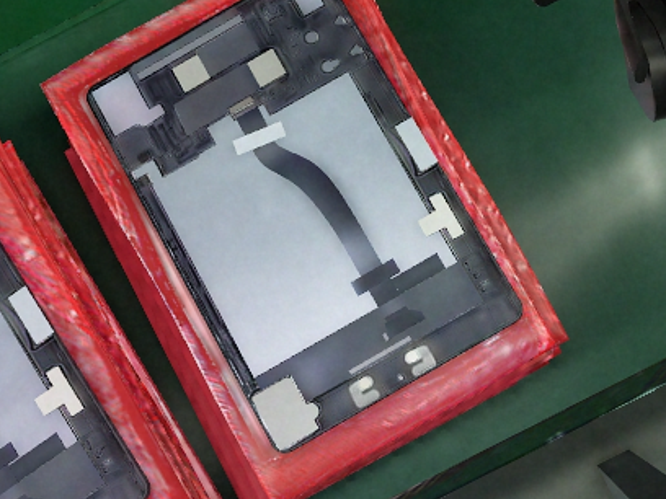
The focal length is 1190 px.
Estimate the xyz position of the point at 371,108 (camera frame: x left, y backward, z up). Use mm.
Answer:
(-23, -704, 83)

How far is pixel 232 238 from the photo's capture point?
27.74 inches

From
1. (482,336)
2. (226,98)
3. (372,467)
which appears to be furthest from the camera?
(372,467)

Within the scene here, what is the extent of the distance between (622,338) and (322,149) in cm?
23.4

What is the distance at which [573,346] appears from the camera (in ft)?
2.510

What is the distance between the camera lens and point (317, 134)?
70.7cm

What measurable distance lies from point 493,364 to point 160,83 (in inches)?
10.28

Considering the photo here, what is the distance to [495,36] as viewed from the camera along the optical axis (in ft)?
2.590

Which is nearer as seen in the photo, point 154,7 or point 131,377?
point 131,377

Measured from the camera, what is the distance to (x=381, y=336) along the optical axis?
681mm

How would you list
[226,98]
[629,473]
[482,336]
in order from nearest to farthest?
[482,336] < [226,98] < [629,473]

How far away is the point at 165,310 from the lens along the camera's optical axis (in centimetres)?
73.5

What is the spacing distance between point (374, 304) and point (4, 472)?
22.1 centimetres

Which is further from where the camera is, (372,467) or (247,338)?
(372,467)

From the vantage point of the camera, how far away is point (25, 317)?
0.656 metres

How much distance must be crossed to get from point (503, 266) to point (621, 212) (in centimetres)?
12.9

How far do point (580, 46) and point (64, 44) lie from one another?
0.350 meters

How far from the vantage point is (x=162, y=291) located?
2.340 ft

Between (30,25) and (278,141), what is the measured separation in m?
0.235

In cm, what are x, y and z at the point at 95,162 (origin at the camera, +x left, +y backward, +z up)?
(14.2, -72.5, 5.2)

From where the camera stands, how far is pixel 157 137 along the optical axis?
0.719 meters

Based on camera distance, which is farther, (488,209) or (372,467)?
(372,467)

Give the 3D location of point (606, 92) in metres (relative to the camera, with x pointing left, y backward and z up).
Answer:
(-0.180, -0.777, 0.104)
